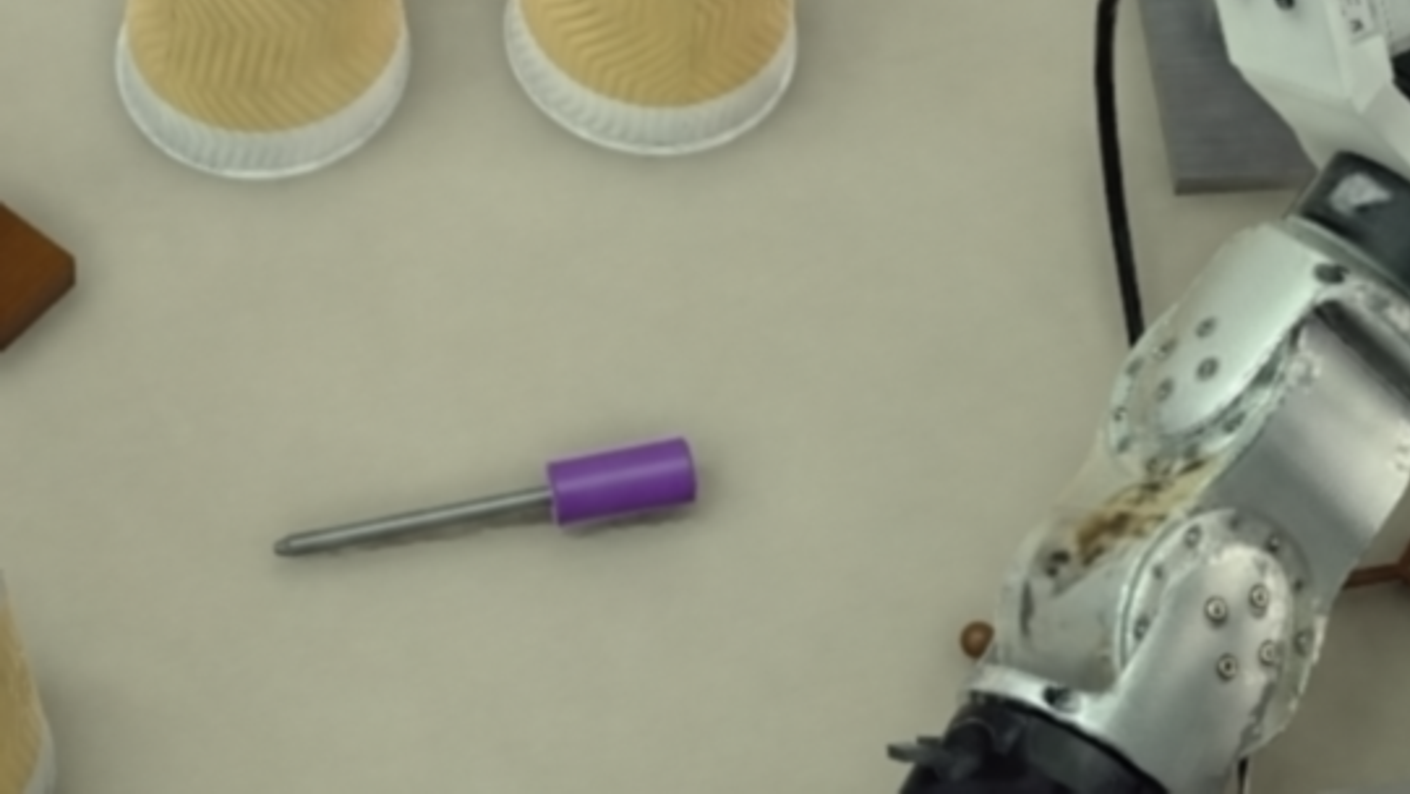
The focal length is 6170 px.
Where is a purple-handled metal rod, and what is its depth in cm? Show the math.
Location: (609, 489)
Opposite edges: (274, 548), (694, 467)
Apparent span = sqrt((694 - 274)**2 + (548 - 467)**2) = 428 px
True span ~ 9.9 cm
Distance = focal length * true span / apparent span = 6170 * 9.9 / 428 = 142.7 cm
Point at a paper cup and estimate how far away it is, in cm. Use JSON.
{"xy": [249, 87], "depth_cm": 146.8}
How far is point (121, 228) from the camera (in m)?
1.481
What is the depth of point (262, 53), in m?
1.459
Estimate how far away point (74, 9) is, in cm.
151.8
